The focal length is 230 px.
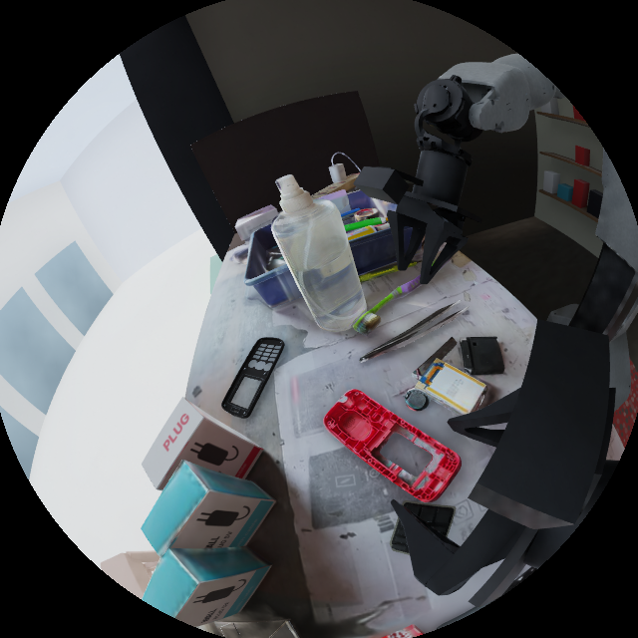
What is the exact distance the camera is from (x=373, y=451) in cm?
15.8

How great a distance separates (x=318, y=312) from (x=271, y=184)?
1.836 ft

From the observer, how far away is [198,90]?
68.7 cm

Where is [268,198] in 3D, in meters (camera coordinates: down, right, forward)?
(-0.378, -0.158, 0.641)

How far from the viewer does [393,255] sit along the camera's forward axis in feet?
1.066

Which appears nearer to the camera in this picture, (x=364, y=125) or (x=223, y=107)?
(x=364, y=125)

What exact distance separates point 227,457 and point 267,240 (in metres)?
0.446

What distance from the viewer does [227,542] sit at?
0.352ft

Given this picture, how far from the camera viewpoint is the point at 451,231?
7.79 inches

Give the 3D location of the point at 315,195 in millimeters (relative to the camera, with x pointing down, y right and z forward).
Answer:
(-334, -9, 561)

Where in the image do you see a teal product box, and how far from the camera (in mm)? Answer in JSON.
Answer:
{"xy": [247, 562], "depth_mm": 96}

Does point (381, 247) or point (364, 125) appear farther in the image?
point (364, 125)

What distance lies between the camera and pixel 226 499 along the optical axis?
108mm

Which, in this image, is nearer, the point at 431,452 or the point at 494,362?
the point at 431,452

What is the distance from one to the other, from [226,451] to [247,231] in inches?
20.94

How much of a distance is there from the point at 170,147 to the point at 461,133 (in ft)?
4.884

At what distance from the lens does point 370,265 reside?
0.330 meters

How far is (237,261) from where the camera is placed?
1.758 feet

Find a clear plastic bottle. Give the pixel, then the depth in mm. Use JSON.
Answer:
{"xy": [318, 239], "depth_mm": 202}
